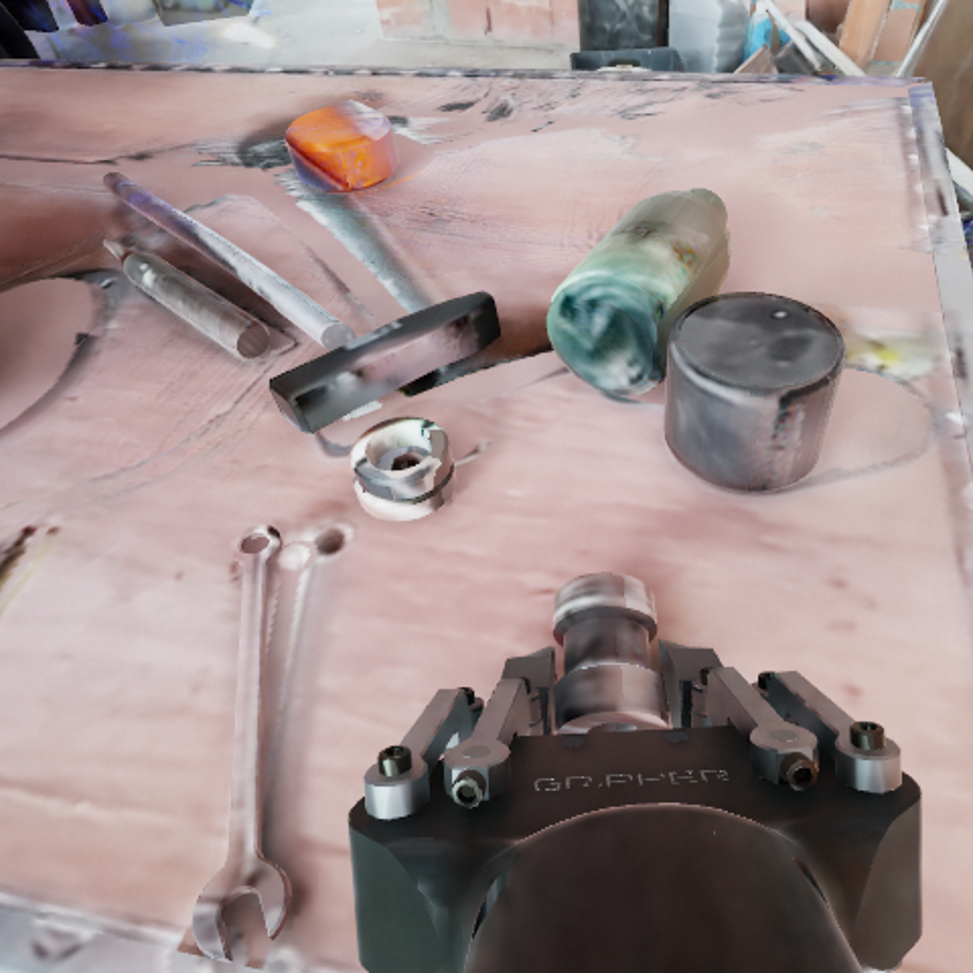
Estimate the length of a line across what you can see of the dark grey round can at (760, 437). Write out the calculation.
Real span ≈ 6.3 cm
Edge pixels: (662, 425), (822, 446)
Span in the image = √((822 − 662)² + (446 − 425)²) = 161 px
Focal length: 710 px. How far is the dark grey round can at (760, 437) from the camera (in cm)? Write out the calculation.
Distance from the camera = focal length × real span ÷ span in the image = 710 × 6.3 ÷ 161 = 27.8 cm
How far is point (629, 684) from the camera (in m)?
0.191
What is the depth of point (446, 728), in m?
0.136
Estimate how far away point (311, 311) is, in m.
0.338
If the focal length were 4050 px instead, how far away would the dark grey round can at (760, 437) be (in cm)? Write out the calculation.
Distance from the camera = focal length × real span ÷ span in the image = 4050 × 6.3 ÷ 161 = 158.5 cm
